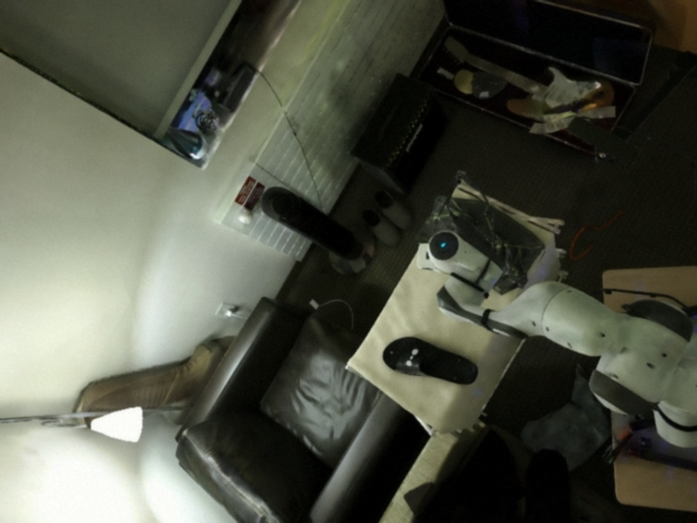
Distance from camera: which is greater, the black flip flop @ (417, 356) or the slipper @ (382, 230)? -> slipper
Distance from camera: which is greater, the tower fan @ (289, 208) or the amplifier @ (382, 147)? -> amplifier
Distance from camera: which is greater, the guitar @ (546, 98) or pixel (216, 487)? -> guitar @ (546, 98)
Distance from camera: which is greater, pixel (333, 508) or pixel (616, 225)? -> pixel (616, 225)
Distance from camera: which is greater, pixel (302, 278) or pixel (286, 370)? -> pixel (302, 278)
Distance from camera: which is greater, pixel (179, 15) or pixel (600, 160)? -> pixel (179, 15)
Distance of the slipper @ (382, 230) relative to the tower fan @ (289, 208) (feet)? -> 2.7
